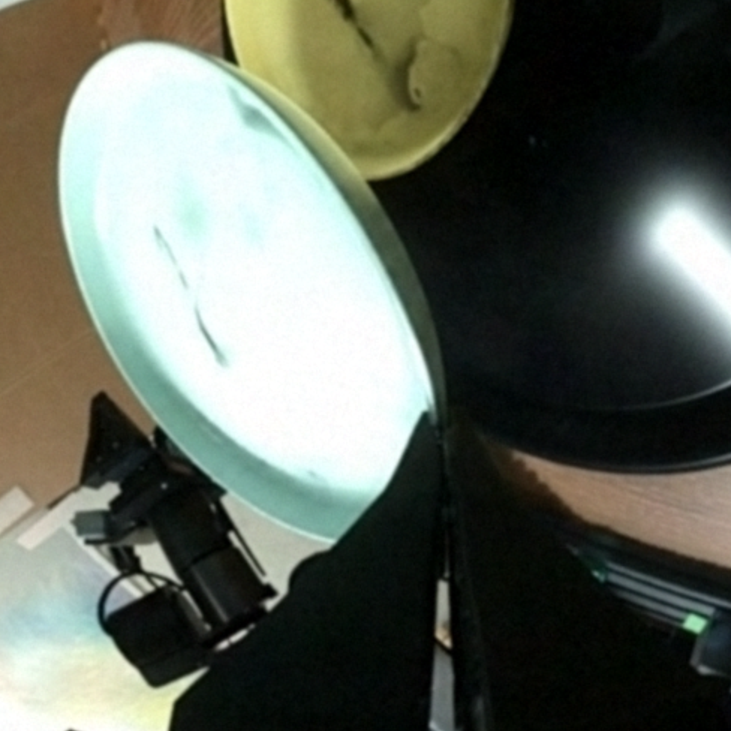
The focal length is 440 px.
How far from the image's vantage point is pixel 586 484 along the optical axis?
23.3 cm

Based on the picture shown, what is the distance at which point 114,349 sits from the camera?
0.651 feet

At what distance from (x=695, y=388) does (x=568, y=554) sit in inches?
5.64

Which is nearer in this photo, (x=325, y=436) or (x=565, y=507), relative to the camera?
(x=325, y=436)

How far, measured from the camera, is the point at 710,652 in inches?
6.29

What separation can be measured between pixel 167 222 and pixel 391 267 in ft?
0.338

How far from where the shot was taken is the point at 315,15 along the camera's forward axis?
0.168 meters

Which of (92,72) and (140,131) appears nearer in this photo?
(92,72)

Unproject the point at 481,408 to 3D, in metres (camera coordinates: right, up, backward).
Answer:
(0.065, -0.025, -0.239)

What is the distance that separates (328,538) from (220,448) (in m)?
0.077

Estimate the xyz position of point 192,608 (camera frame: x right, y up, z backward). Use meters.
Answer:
(-0.141, -0.196, -0.297)

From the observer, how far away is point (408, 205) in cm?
20.9

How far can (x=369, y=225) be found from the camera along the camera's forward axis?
0.072 metres

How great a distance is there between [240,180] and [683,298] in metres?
0.151

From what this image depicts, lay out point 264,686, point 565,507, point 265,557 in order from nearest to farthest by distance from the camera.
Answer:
point 264,686 < point 565,507 < point 265,557

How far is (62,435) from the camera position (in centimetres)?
62.7

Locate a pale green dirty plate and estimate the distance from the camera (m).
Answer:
(313,426), 0.154 m

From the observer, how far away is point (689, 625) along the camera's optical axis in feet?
0.658
